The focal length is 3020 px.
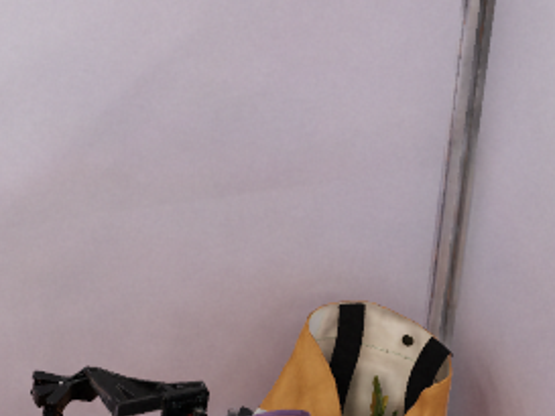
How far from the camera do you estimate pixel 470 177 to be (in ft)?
10.87

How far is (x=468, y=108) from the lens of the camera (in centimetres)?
325.6

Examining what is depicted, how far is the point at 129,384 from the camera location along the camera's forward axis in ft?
10.19

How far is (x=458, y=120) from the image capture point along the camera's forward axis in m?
3.25

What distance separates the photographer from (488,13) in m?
3.16

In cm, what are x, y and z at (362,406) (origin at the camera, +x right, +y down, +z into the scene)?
(9.5, 22.3, 338.5)

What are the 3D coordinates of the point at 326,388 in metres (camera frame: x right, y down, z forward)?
(0.053, 0.196, 3.280)

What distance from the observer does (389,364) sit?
3376 millimetres

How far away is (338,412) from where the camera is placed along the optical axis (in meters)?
3.27

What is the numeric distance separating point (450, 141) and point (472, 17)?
0.19 m

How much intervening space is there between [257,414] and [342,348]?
355 mm

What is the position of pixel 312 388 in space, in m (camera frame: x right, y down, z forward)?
(0.038, 0.197, 3.288)

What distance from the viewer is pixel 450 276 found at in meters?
3.42

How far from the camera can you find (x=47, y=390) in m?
3.13
